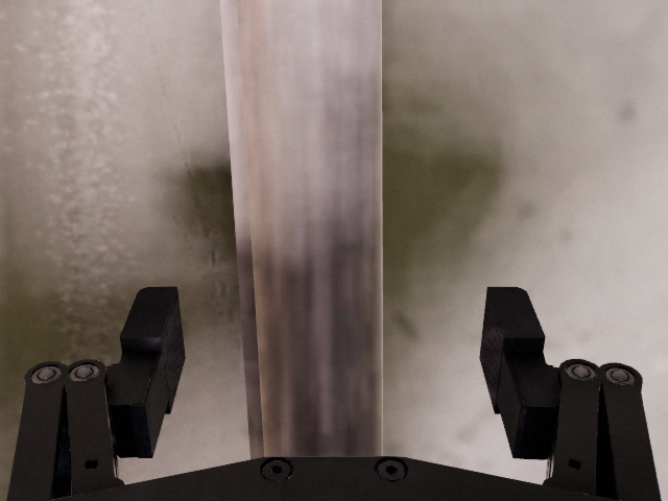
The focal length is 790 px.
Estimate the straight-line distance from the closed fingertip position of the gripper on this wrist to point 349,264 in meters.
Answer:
0.020

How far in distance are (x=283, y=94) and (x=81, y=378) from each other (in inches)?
2.73

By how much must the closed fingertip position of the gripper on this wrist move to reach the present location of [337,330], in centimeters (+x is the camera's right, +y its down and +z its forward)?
(0.1, 0.1, 1.8)

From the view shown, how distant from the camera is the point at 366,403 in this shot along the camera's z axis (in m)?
0.192

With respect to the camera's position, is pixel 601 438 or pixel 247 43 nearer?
pixel 601 438

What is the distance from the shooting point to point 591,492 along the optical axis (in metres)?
0.113

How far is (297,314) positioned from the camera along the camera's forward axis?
7.10 inches

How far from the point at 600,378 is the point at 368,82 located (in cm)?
7.6

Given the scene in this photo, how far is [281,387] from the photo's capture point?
189 mm

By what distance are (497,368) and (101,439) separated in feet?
0.240

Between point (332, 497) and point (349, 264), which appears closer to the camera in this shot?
point (332, 497)

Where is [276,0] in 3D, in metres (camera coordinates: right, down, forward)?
(-0.012, -0.050, 0.158)

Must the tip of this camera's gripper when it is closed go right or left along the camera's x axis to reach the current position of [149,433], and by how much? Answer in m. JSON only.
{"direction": "left", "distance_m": 0.032}

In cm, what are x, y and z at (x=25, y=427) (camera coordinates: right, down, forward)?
(-4.9, 2.8, 12.5)

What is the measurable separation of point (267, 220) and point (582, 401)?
7.8 centimetres

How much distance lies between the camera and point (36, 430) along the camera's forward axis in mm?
124

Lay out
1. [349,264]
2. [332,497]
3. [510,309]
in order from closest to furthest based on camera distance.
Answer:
[332,497] < [510,309] < [349,264]

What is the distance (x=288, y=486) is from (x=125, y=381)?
0.044m

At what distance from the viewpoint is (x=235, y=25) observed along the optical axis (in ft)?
0.558

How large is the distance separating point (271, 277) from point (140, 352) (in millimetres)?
41

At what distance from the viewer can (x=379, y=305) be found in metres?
0.188

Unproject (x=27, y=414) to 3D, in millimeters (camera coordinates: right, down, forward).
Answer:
(-49, 26, 127)

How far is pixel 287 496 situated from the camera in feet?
0.354

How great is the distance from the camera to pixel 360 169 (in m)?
0.172

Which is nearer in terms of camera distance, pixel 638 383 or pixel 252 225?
pixel 638 383

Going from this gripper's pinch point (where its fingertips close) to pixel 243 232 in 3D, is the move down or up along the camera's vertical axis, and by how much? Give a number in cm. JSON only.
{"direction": "up", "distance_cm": 2.1}

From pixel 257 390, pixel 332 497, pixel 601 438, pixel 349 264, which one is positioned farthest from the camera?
pixel 257 390
